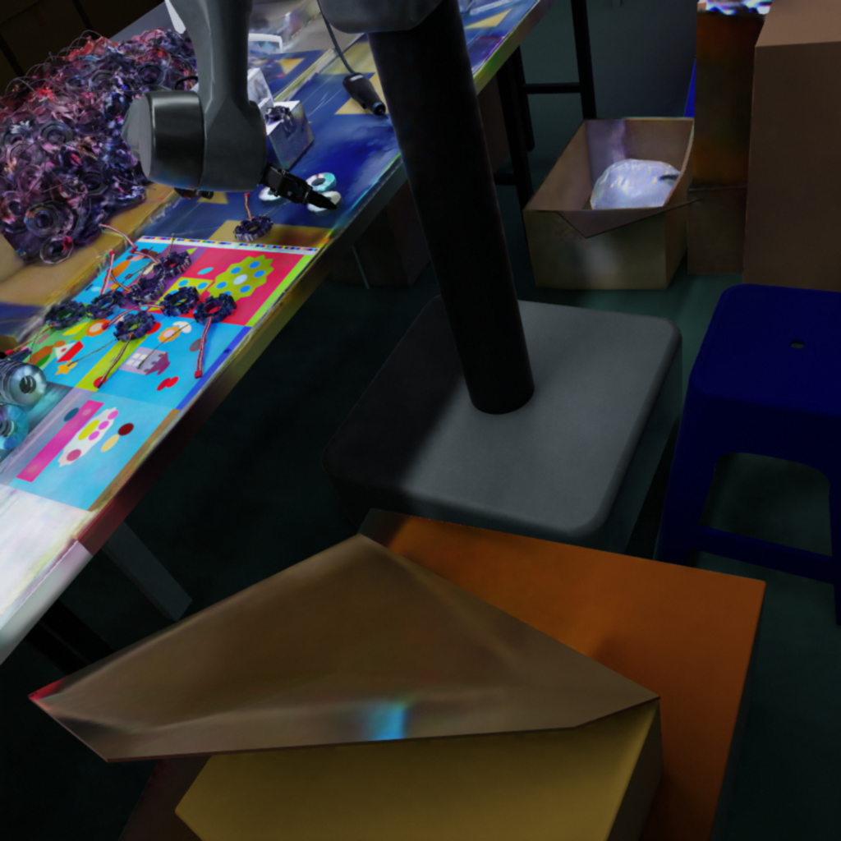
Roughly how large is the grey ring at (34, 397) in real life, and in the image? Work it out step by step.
Real span ≈ 6.0 cm
Opposite edges: (25, 363), (25, 405)
Span in pixels = 405 - 363 = 42 px
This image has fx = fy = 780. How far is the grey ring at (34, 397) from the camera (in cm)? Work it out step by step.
Distance from the camera = focal length · real span / span in pixels = 780 · 6.0 / 42 = 111.4 cm
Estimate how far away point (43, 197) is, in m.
1.38
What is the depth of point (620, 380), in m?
1.48
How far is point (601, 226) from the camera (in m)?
1.84
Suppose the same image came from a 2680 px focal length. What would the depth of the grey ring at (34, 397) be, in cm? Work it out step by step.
Distance from the camera = focal length · real span / span in pixels = 2680 · 6.0 / 42 = 382.9 cm
